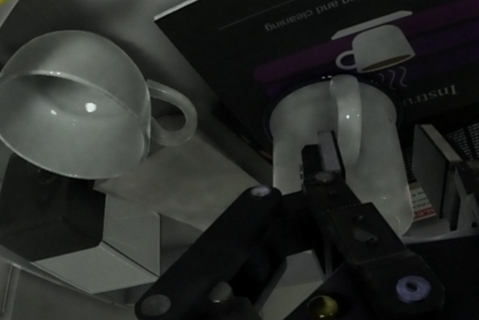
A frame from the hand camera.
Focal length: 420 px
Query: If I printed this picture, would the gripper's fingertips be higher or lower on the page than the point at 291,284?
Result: higher
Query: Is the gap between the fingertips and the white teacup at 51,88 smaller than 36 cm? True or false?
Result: true
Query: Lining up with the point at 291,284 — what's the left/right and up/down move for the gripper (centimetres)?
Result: left 3.4 cm, down 22.0 cm
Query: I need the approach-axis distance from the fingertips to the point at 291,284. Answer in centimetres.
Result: 16.3 cm
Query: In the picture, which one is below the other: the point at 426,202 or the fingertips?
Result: the point at 426,202
